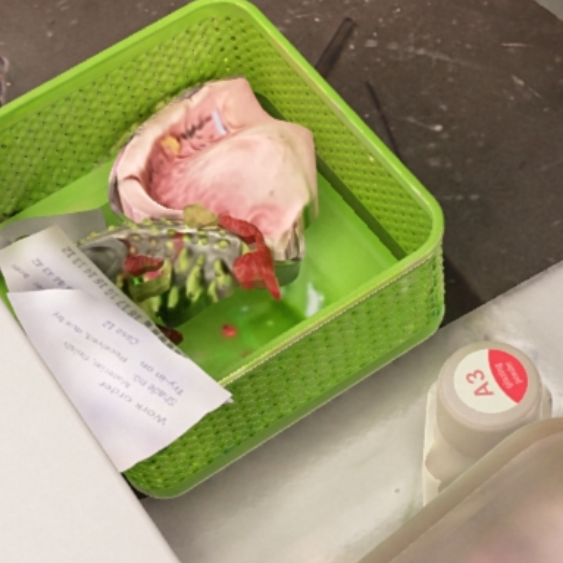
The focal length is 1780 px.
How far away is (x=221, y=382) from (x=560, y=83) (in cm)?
20.7

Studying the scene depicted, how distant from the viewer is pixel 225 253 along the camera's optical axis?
0.57m

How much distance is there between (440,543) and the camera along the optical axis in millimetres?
463

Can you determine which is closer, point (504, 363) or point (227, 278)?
point (504, 363)

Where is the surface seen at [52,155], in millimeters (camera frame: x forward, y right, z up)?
(612, -79, 43)

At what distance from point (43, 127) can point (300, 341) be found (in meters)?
0.13

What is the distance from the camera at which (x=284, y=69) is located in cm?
60.5

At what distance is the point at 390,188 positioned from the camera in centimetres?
57.7

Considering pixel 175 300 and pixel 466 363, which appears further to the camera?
pixel 175 300

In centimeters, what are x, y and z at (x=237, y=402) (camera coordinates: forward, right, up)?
(54.1, -1.3, -3.7)

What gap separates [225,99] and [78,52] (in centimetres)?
8.0

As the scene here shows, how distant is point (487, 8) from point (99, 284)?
0.22 meters

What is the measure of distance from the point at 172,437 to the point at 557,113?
0.22 meters

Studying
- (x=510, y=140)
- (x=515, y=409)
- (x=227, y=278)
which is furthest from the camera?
(x=510, y=140)

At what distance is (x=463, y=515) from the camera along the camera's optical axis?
1.543 ft

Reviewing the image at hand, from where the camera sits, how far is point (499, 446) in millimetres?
499

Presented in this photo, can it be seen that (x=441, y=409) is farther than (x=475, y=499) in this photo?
Yes

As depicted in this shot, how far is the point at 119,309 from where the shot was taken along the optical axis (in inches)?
20.56

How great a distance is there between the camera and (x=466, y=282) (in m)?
0.61

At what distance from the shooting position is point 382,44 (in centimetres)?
67.2

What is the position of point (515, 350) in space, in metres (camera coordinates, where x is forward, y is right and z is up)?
(0.517, 0.068, -0.020)

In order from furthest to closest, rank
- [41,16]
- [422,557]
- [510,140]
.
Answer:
[41,16]
[510,140]
[422,557]

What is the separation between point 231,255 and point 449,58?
0.14m
